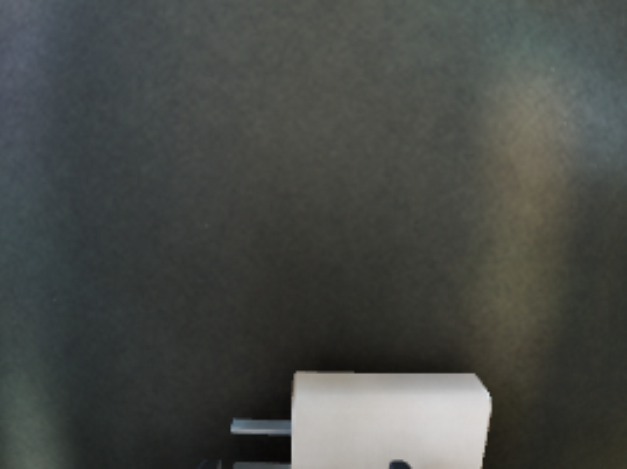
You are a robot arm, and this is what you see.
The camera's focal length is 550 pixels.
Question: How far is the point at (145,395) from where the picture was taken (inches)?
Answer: 5.1 inches.

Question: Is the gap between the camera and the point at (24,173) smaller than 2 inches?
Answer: No.

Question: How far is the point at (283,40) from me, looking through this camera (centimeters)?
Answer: 11.8 centimeters.

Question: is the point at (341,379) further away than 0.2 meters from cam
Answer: No.

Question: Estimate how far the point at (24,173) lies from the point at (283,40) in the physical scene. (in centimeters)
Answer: 6.9 centimeters.

